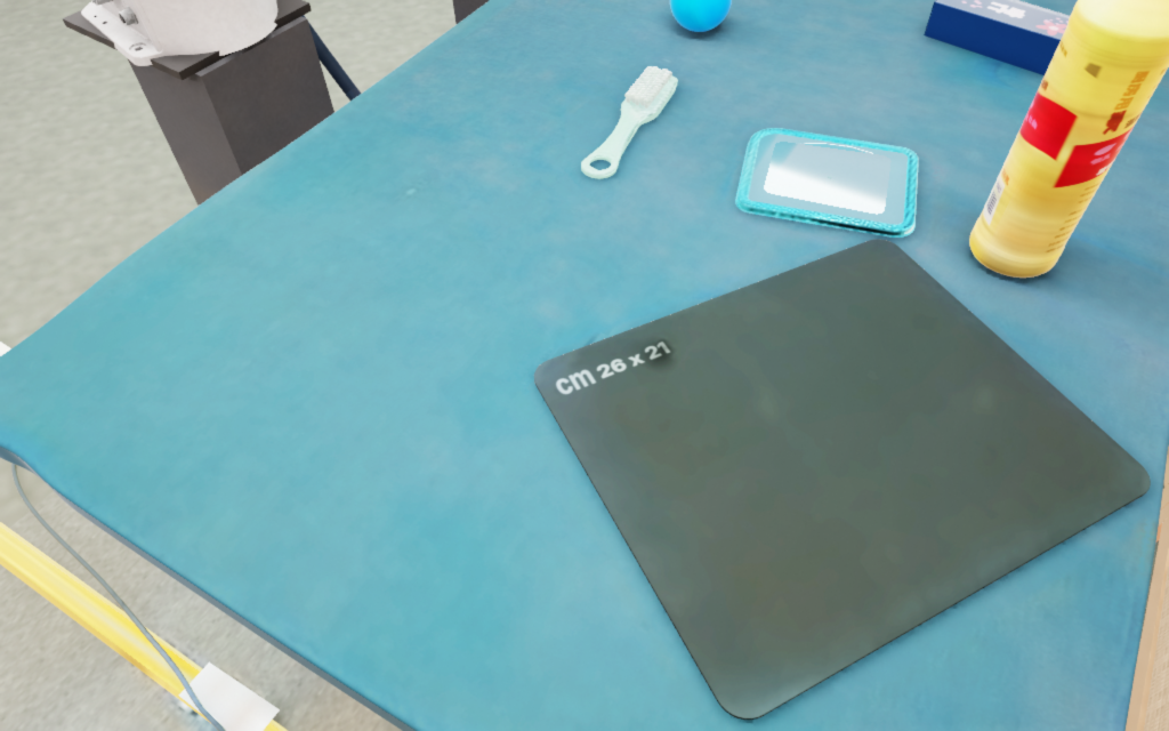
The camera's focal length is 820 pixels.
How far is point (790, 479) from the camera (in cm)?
48.7
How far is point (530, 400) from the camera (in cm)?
53.5
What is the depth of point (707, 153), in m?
0.706
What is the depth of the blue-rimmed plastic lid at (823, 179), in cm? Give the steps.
Real size ≈ 13.8 cm
Edges: (743, 166), (916, 195)
Size in pixels = √((916 − 743)² + (195 − 166)²) = 175 px
Distance from the camera = focal length × real size / size in pixels = 820 × 13.8 / 175 = 64.7 cm
